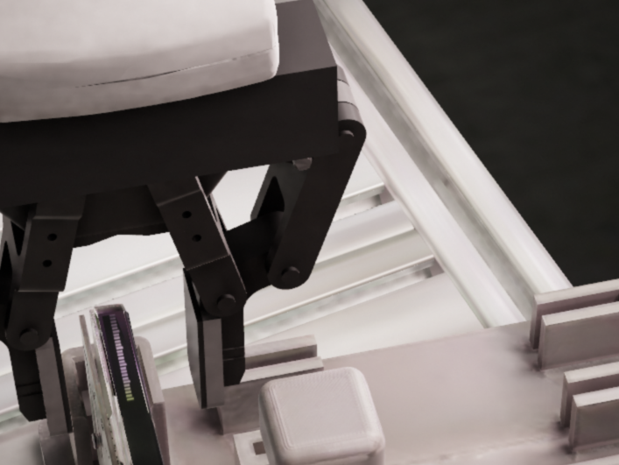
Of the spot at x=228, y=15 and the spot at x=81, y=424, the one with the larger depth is the spot at x=81, y=424.
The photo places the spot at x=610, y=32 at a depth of 2.2 m.
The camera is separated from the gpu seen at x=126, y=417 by 0.7 m.
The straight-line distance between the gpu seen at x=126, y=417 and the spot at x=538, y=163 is 1.4 m.
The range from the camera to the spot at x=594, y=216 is 2.0 m.
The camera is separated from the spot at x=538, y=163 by 2.1 m.
